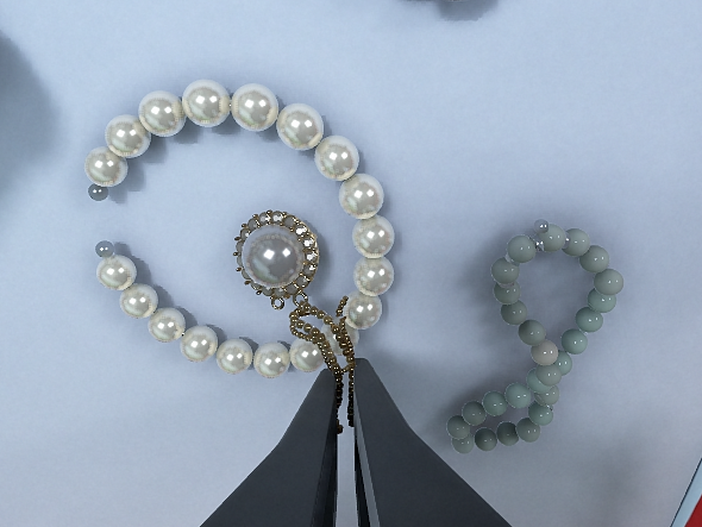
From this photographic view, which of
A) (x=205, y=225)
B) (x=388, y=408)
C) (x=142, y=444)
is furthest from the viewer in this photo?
(x=142, y=444)

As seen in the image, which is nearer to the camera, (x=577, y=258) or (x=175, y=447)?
(x=577, y=258)

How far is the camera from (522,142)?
10.2 centimetres

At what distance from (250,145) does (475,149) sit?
0.045 meters

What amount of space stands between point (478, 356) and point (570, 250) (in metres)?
0.036

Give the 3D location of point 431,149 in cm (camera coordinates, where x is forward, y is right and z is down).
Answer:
(10.3, 1.6, -2.3)

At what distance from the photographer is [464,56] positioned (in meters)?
0.094

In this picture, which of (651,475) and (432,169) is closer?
(432,169)

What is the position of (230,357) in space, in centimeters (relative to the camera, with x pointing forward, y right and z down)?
(11.8, -2.8, 2.2)

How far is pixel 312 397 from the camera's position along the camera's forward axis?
0.316 ft

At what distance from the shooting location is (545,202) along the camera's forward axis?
0.356ft

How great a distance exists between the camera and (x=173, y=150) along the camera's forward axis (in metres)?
0.102

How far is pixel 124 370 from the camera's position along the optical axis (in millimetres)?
130

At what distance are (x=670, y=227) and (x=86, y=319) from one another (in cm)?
13.6

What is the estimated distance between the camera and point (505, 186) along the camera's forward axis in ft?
0.350

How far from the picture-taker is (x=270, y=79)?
0.096 metres

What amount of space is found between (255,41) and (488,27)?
43 millimetres
